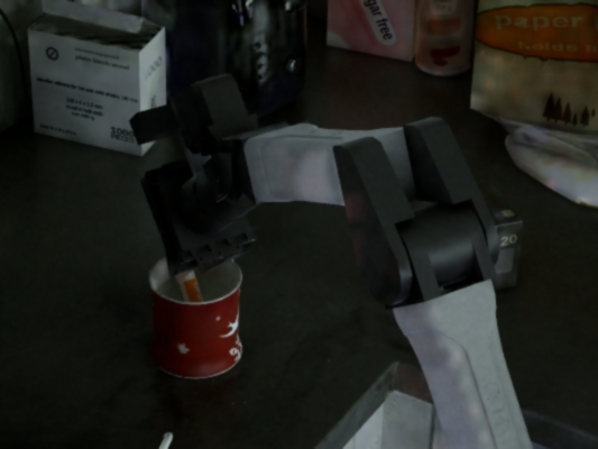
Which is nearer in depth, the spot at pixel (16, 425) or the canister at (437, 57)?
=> The spot at pixel (16, 425)
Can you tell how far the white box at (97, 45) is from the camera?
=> 2.08 meters
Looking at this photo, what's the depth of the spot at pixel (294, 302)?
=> 1.90 meters
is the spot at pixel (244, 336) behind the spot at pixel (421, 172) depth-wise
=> Yes
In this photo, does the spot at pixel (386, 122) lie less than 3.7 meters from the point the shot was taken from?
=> Yes
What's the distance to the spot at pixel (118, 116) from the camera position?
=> 2.13 meters
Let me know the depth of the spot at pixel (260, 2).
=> 2.14 meters
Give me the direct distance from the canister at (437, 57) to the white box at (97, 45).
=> 0.47 meters
